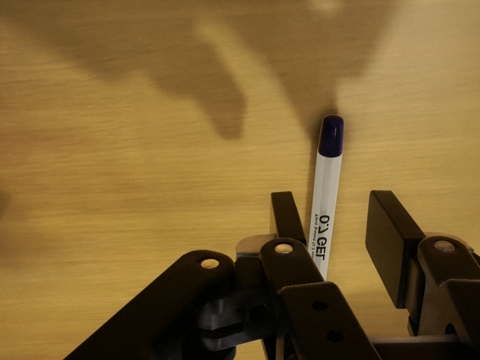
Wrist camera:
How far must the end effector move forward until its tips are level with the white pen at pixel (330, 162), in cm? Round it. 3 cm
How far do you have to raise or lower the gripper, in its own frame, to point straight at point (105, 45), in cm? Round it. Up: 5 cm
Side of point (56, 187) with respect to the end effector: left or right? Left
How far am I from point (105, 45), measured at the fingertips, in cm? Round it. 10 cm
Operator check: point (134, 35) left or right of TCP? Left
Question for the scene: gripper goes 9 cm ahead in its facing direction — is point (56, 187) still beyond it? No
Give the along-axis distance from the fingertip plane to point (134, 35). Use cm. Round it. 3 cm
